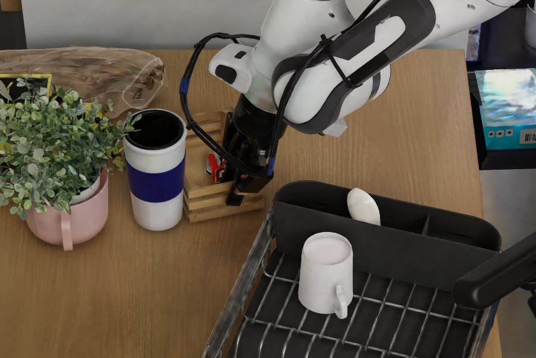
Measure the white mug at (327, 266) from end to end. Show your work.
Real size ~ 10.5 cm
Endpoints: (323, 313), (331, 232)
Size in the image = sqrt((331 - 323)**2 + (313 - 232)**2) = 81 px
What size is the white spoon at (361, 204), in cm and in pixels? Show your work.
Real size ~ 4.2 cm
Endpoints: (346, 201), (378, 209)
Size in the image = sqrt((378 - 346)**2 + (209 - 201)**2) = 33 px
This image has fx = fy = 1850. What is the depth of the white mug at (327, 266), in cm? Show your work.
Depth = focal length * real size / size in the image = 1850 * 10.5 / 81 = 239.8 cm
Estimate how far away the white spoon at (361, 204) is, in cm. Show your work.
Depth = focal length * real size / size in the image = 1850 * 4.2 / 33 = 235.5 cm
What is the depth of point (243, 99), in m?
2.449
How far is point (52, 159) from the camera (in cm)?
244.4
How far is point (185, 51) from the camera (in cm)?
285.1
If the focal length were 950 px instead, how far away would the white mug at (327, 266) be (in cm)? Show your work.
Depth = focal length * real size / size in the image = 950 * 10.5 / 81 = 123.1 cm
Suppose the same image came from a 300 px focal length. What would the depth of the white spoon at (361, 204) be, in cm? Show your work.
Depth = focal length * real size / size in the image = 300 * 4.2 / 33 = 38.2 cm
